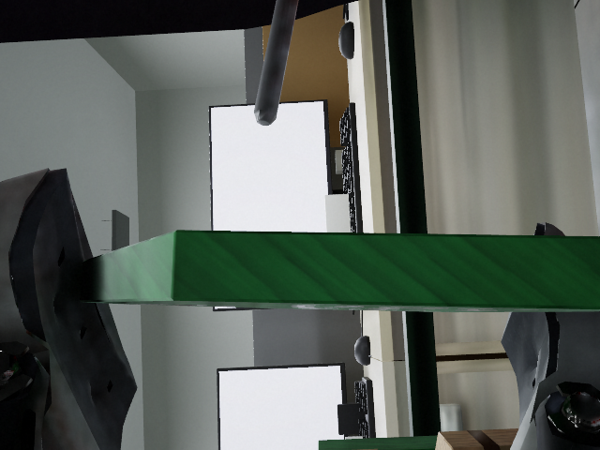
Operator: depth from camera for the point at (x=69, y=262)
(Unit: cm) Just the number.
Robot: 10.2
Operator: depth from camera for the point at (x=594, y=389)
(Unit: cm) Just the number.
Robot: 8.0
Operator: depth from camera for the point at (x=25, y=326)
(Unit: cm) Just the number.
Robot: 8.3
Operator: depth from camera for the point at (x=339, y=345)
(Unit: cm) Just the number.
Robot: 190.3
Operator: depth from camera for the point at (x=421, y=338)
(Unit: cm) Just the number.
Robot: 99.9
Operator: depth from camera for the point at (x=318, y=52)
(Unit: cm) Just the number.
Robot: 195.5
